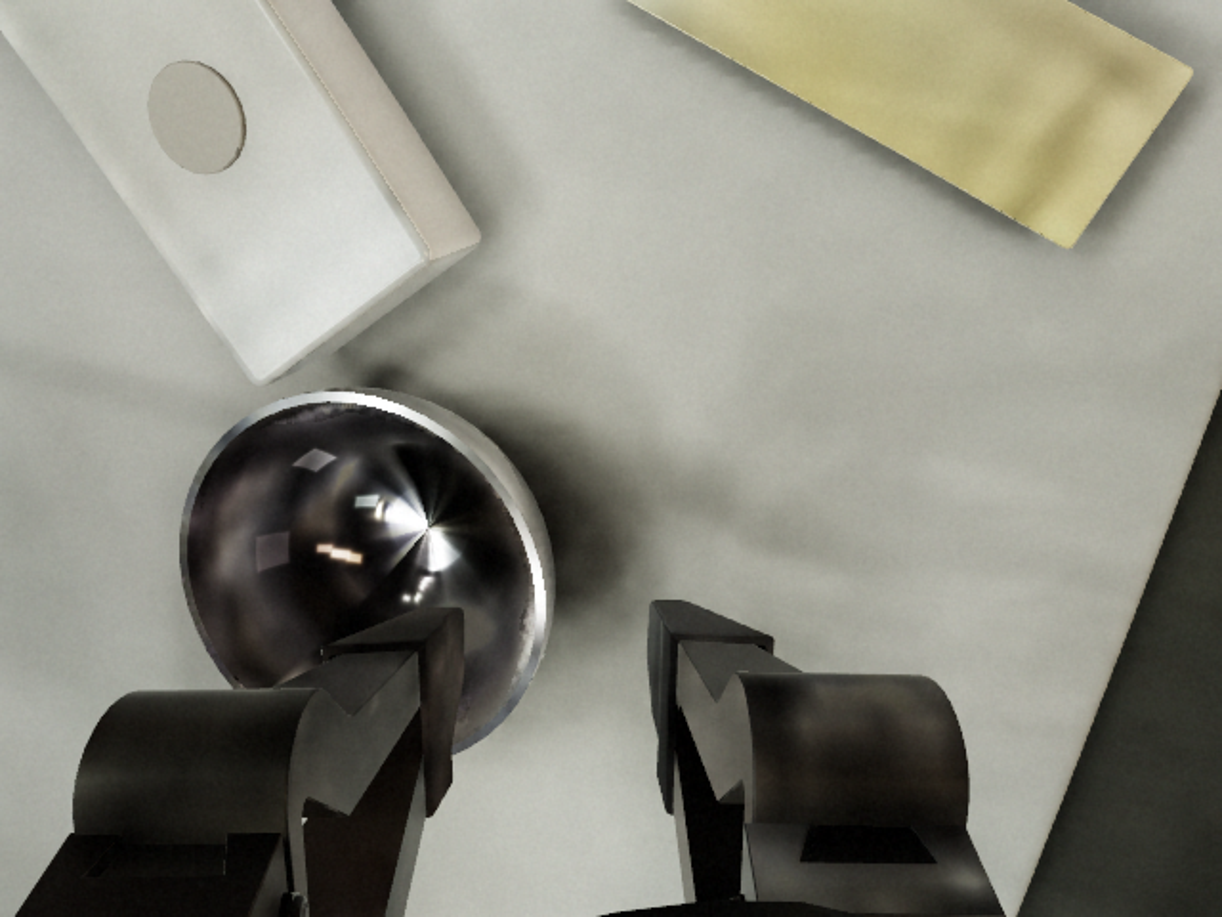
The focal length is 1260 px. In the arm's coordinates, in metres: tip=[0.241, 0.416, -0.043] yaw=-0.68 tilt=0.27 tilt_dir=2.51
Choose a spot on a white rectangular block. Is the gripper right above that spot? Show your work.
White rectangular block: at (308, 256)
Spot straight below the gripper: (605, 576)
Offset right in the image ≈ -0.040 m
Offset up in the image ≈ 0.055 m
Image right, in the arm's axes = (cos(yaw), sin(yaw)) = (cos(-0.68), sin(-0.68)) = (0.778, -0.629)
Image up, in the arm's axes = (-sin(yaw), cos(yaw)) = (0.629, 0.778)
Move = offset right · image right + offset up · image up = -0.040 · (0.778, -0.629) + 0.055 · (0.629, 0.778) = (0.003, 0.068) m
Target = tip + move = (0.241, 0.416) + (0.003, 0.068) = (0.244, 0.484) m
Length of the move = √(0.003² + 0.068²) = 0.068 m
Lined up (within 0.02 m)? 0.068 ≥ 0.02, so no
